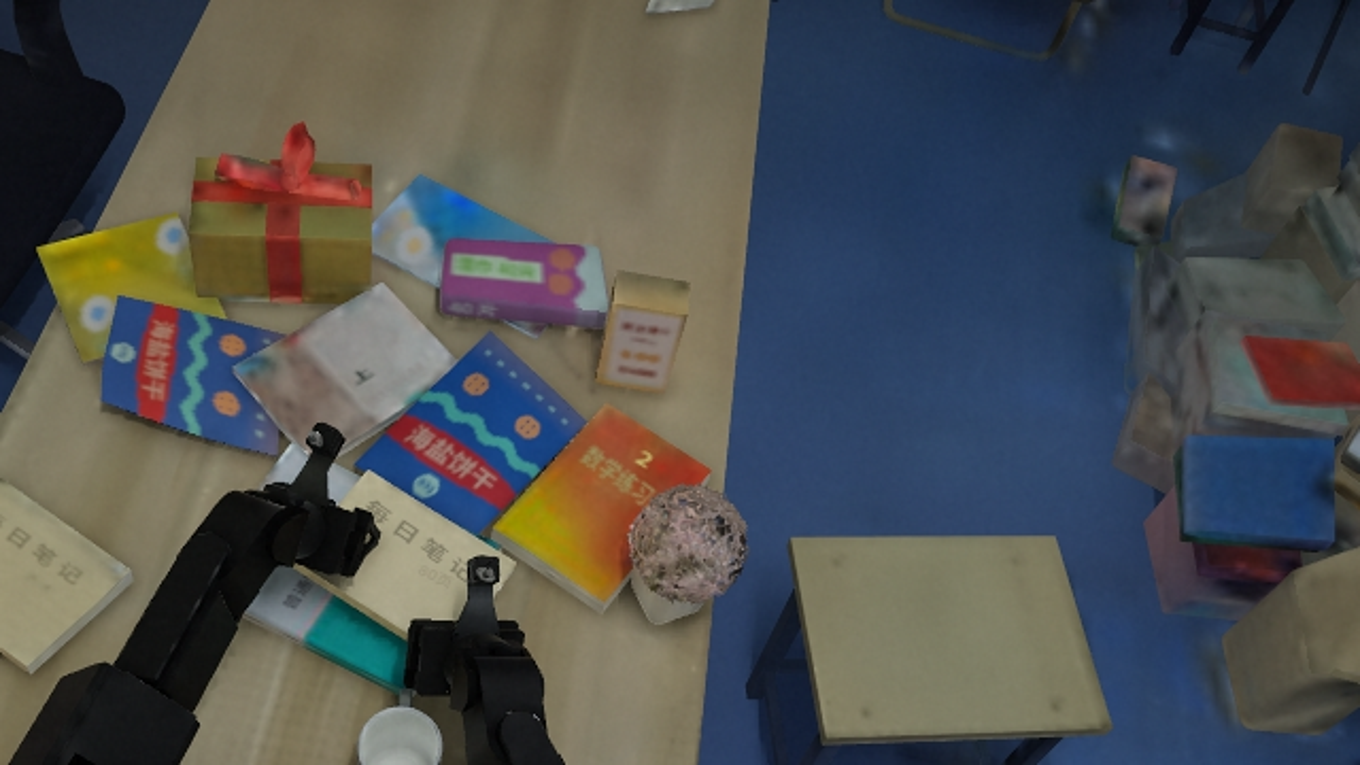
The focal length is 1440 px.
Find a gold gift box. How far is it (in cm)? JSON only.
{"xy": [247, 226], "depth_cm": 167.5}
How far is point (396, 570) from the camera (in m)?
1.502
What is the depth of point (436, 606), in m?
1.493
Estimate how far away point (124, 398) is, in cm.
162.0
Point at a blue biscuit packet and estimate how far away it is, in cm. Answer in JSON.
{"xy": [183, 362], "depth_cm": 166.2}
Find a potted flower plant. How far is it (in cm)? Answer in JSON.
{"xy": [672, 576], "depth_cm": 149.2}
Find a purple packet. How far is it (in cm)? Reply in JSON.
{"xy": [540, 277], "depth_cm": 180.2}
